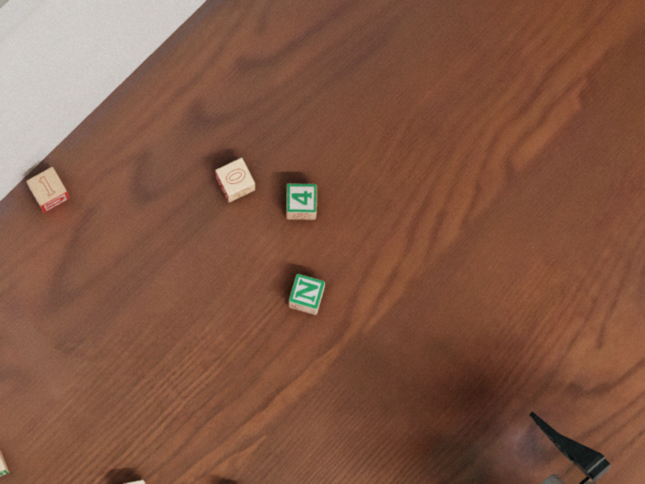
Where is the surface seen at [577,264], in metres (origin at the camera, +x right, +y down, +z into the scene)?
(0.255, 0.022, 1.922)

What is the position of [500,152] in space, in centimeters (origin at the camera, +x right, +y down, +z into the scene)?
(18.1, -9.0, 194.5)

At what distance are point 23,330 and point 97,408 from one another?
10.7 cm

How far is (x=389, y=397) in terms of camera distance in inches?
74.27

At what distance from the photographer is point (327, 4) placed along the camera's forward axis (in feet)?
6.481

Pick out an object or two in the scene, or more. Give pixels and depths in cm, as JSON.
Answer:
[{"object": "green topped block", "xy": [297, 205], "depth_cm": 189.7}, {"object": "wooden block", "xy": [51, 186], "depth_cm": 189.4}]

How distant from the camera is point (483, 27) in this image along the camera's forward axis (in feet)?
6.479

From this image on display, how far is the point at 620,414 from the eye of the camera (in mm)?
1889

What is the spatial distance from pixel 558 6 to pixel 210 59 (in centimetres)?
36.2

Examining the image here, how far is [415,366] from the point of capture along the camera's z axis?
74.56 inches

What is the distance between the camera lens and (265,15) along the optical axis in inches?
77.59

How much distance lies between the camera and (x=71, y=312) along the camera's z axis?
1896 mm

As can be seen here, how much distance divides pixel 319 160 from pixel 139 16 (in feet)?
0.788

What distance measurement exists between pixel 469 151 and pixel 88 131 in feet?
1.264

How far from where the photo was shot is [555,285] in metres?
1.916
